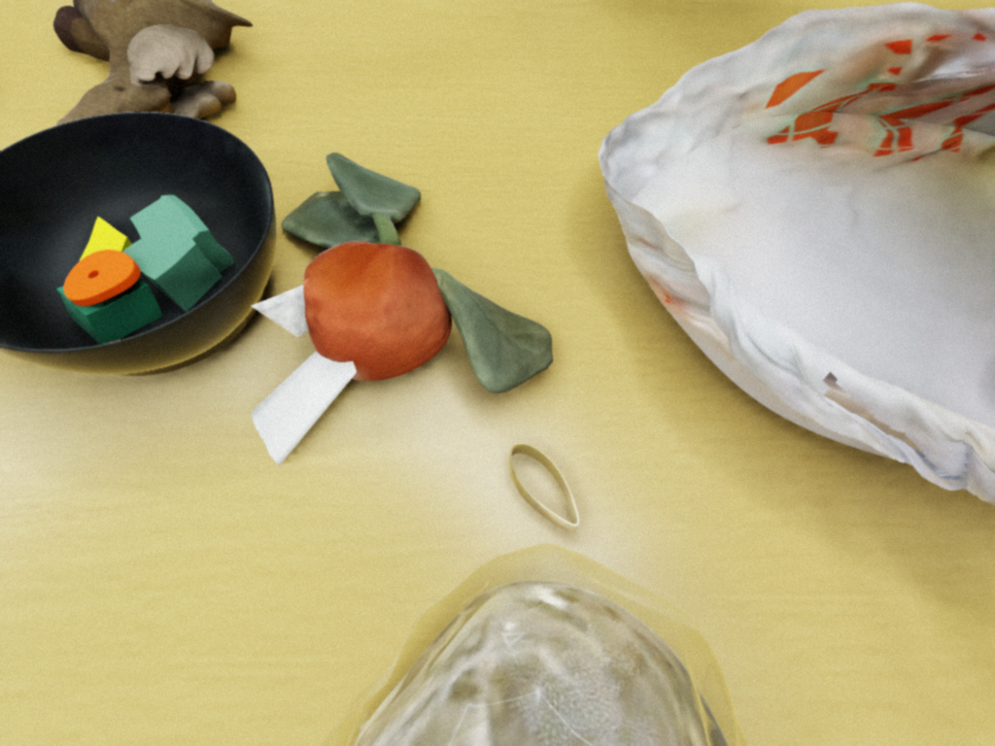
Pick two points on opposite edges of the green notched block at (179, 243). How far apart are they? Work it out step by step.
True span ≈ 4.5 cm
Edges: (146, 276), (202, 222)
Apparent span = √((202 − 146)² + (276 − 222)²) = 78 px
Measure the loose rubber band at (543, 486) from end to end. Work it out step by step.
True span ≈ 5.3 cm
Edges: (511, 447), (577, 526)
Apparent span = √((577 − 511)² + (526 − 447)²) = 103 px
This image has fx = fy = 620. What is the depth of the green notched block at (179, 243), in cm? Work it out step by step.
Distance from the camera = focal length × true span / apparent span = 620 × 4.5 / 78 = 35.8 cm
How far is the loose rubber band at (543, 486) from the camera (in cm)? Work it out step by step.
Distance from the camera = focal length × true span / apparent span = 620 × 5.3 / 103 = 31.9 cm
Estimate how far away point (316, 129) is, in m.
0.466
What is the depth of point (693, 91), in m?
0.454
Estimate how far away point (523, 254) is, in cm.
41.1
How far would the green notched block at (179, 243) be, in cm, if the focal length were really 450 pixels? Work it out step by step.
Distance from the camera = focal length × true span / apparent span = 450 × 4.5 / 78 = 26.0 cm
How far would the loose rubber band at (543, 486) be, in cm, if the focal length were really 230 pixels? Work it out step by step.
Distance from the camera = focal length × true span / apparent span = 230 × 5.3 / 103 = 11.8 cm
